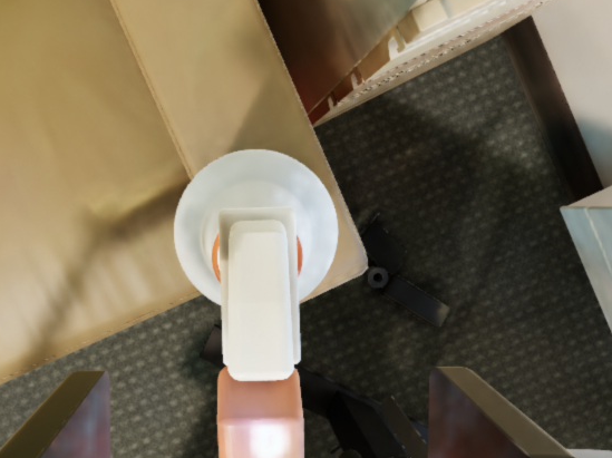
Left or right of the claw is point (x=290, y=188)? Right.
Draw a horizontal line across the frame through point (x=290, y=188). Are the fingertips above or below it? Below.
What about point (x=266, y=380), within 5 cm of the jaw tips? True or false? True.
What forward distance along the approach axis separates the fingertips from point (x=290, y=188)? About 15.9 cm.
